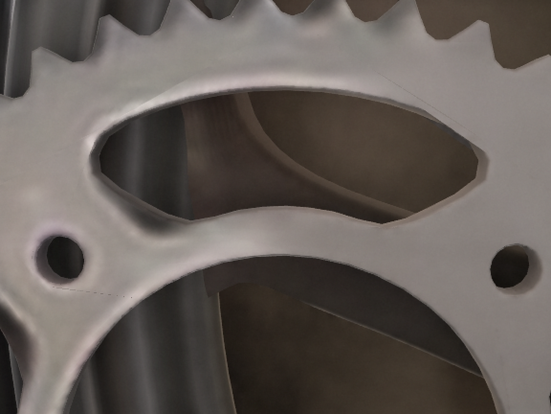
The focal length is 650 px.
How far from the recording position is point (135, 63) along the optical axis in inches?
4.14

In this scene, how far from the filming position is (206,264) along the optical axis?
0.353 feet

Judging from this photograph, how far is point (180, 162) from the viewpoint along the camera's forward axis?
0.14 m

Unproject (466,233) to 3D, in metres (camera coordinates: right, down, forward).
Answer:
(0.031, 0.004, 0.107)

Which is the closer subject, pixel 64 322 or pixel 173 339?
pixel 64 322

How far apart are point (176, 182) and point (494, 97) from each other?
0.07 metres

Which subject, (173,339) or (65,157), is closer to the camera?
(65,157)

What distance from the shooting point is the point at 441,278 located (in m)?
0.11

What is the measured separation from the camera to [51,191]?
0.11 meters

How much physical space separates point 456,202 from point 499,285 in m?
0.03

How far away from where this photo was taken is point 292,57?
10.5cm

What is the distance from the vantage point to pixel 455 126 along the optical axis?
0.10 metres

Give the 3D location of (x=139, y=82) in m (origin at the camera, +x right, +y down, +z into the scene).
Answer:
(-0.022, -0.020, 0.105)

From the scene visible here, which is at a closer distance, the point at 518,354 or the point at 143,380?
the point at 518,354

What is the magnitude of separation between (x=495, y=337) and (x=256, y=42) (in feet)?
0.20

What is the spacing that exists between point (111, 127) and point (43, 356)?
0.133 feet

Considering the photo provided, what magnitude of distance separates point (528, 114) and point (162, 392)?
93 mm

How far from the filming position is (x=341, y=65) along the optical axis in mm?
105

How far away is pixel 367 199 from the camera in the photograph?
0.14m

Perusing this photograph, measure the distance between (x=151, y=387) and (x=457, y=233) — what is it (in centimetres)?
7.4

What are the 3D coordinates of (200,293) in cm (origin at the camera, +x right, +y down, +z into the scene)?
(-1.6, 1.9, 14.2)
